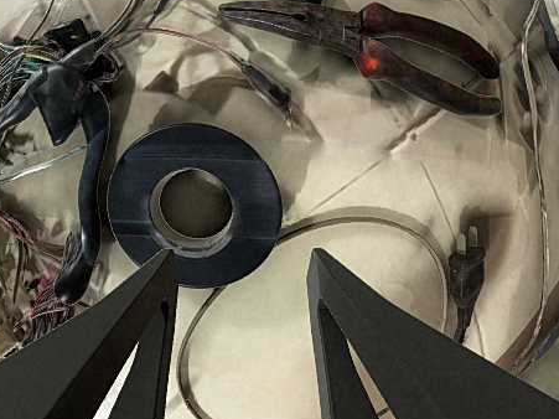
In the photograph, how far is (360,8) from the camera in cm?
12.3

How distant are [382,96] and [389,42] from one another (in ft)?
0.106

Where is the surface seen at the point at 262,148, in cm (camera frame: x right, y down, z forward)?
(-0.8, -2.8, 12.8)

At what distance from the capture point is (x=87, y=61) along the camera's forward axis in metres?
0.092

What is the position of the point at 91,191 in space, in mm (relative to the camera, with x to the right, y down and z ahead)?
(-86, -8, 110)

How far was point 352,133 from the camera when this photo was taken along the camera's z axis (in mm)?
132

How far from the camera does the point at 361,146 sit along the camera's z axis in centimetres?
13.4

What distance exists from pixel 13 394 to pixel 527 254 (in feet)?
0.884

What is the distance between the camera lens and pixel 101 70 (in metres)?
0.112

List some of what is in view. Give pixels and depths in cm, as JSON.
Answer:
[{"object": "black plug", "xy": [462, 270], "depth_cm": 13.4}, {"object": "black electrical tape roll", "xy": [127, 208], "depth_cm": 10.7}]

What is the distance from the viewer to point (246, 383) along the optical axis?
14.6cm

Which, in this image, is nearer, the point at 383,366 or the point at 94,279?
the point at 383,366

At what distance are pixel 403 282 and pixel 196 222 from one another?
0.116 metres

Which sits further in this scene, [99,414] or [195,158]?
[99,414]

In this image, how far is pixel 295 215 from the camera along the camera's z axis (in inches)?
5.30

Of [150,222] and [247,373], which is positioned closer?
[150,222]

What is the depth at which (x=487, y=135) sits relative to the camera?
0.471 feet

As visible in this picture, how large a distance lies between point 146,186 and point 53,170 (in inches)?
2.58
